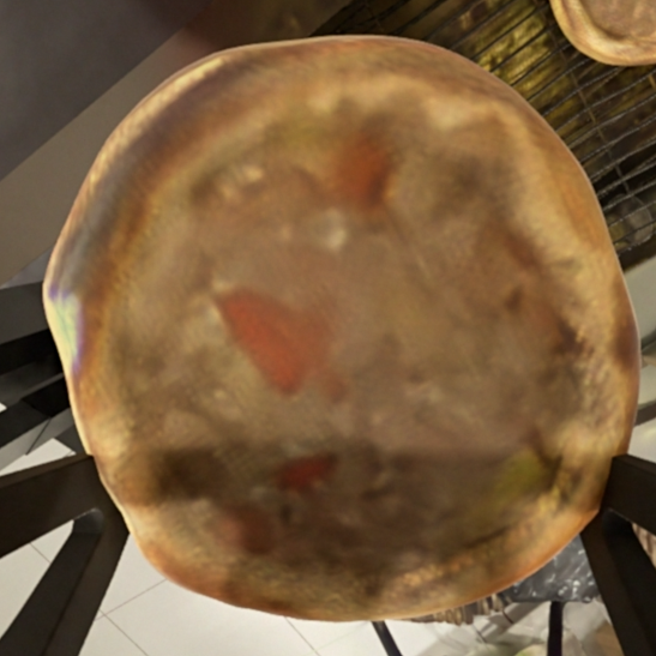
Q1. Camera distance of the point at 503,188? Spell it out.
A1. seventy-one millimetres

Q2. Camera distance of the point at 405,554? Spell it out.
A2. eighty-six millimetres

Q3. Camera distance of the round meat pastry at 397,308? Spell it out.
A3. seventy-eight millimetres

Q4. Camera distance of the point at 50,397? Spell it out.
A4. seven hundred thirty-one millimetres

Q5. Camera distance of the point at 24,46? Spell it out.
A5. two hundred four millimetres

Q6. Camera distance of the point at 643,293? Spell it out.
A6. three hundred nine millimetres

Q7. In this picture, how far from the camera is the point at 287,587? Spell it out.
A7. eighty-seven millimetres

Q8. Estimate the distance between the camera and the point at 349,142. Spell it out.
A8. seventy-three millimetres

